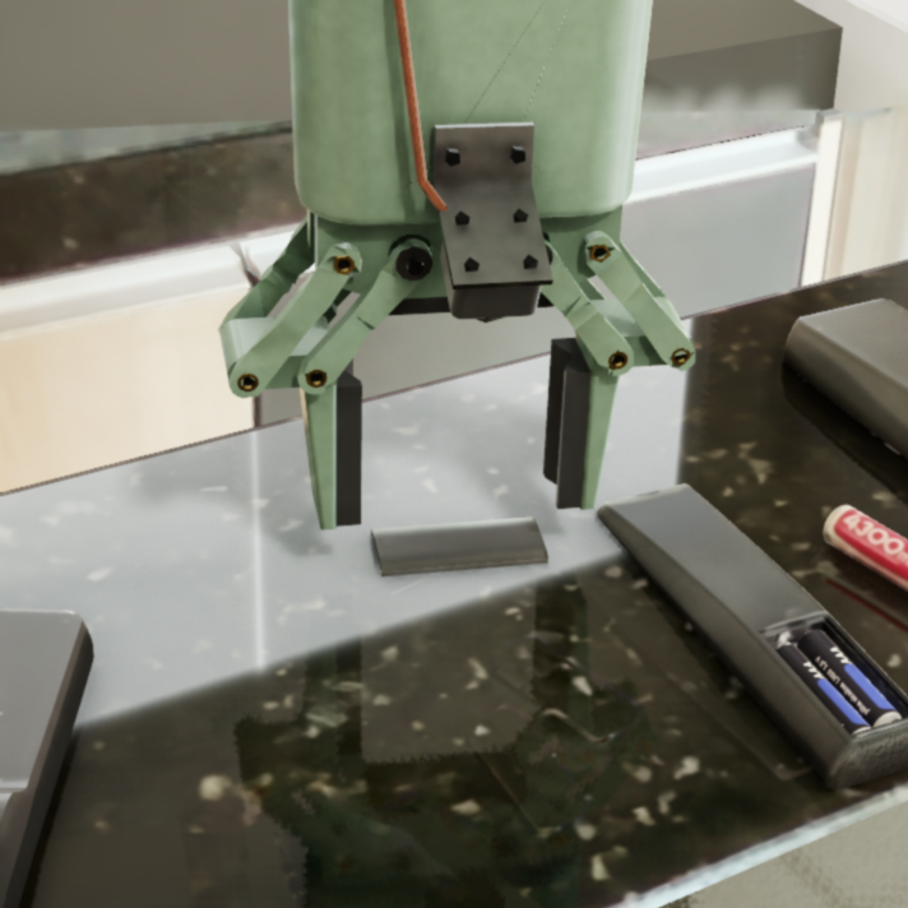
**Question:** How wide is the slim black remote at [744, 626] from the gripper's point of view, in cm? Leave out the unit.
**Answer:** 3.5

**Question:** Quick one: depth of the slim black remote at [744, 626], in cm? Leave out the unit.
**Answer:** 63.2

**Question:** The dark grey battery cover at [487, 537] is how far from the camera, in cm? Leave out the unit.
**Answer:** 68.2

